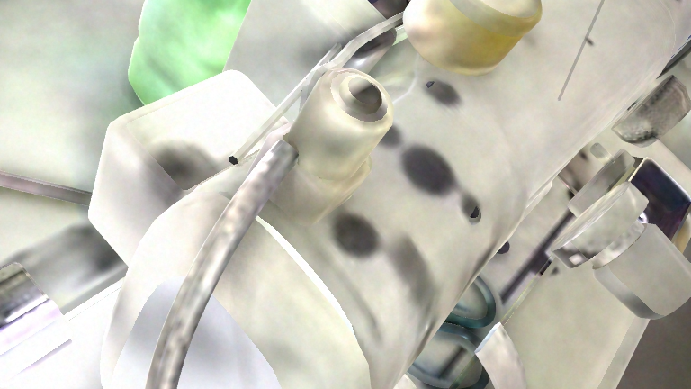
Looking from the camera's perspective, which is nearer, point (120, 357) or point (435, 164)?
point (435, 164)

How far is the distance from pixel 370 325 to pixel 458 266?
0.039 meters

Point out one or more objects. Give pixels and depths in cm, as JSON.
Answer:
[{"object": "teal handled scissors", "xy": [447, 326], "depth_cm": 43.2}, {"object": "cream hollow cylinder", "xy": [364, 112], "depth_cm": 13.2}]

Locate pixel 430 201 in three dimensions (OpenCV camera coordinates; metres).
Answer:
(0.024, 0.002, 0.176)

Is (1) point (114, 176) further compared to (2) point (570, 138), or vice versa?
(2) point (570, 138)

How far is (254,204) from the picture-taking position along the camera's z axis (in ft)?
0.444

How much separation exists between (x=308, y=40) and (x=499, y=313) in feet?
1.020

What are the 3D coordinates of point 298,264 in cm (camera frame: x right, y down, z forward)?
(-1.2, 1.7, 15.3)

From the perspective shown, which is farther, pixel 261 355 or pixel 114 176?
pixel 114 176

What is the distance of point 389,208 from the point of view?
166mm

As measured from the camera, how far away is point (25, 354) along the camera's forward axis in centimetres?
31.4

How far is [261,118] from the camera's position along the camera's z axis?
21.7 cm

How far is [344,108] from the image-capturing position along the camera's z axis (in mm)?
131

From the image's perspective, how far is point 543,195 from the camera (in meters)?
0.563

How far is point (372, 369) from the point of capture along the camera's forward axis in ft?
0.503

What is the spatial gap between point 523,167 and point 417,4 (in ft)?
0.217

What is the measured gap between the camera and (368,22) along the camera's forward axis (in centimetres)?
22.6

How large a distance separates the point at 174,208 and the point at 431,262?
0.068 m
